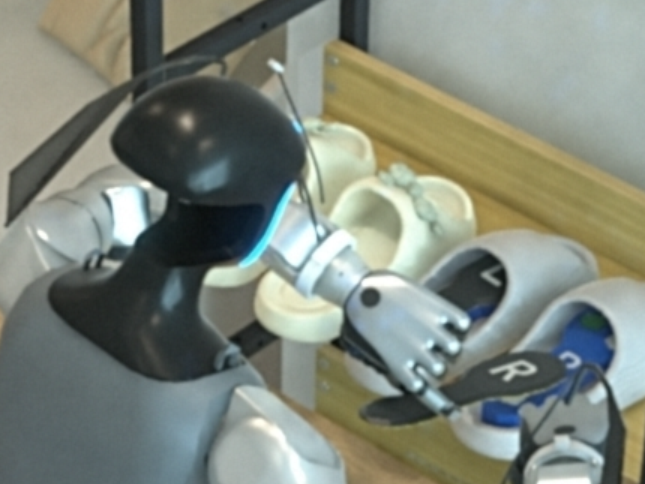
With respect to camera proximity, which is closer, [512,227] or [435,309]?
[435,309]

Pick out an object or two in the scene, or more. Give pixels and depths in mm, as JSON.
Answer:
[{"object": "liner", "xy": [476, 382], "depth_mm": 2334}]

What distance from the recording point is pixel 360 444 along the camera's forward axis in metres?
2.543

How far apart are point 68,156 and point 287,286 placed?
272 mm

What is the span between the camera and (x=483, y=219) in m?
2.666

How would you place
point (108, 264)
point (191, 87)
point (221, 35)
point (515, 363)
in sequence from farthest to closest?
point (108, 264) > point (221, 35) > point (515, 363) > point (191, 87)

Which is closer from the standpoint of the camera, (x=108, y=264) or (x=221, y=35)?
(x=221, y=35)

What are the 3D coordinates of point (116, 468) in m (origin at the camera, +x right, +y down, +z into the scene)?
(-0.150, 0.164, 2.084)

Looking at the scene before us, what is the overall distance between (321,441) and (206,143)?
241mm

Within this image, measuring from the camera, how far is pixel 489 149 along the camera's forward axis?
266.5 centimetres

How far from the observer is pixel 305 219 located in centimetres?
226.4

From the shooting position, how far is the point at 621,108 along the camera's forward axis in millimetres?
2613

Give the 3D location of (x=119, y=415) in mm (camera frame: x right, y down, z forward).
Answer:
(-147, 126, 2075)

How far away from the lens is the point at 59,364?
6.919 ft

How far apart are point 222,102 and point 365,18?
750 millimetres

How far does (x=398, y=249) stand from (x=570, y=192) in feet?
0.605

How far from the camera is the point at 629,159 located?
2.636m

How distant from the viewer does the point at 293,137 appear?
206.6 cm
